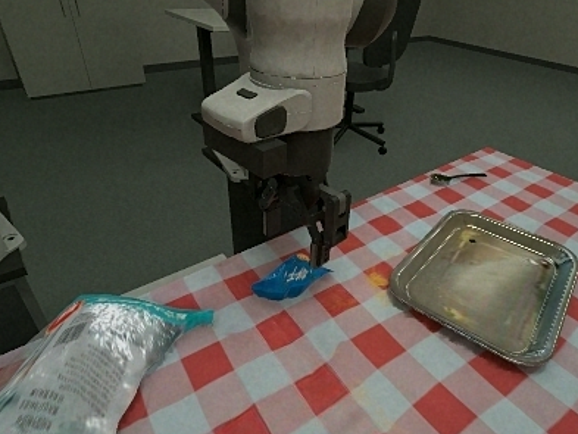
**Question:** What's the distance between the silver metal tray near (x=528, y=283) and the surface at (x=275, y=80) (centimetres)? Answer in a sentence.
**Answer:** That's roughly 42.9 cm.

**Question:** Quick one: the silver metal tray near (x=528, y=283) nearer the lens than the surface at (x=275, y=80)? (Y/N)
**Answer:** N

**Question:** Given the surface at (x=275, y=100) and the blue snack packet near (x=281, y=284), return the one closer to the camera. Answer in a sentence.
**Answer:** The surface at (x=275, y=100) is nearer.

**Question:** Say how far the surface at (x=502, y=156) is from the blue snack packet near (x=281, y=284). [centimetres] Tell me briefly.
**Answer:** Around 63.9 cm.

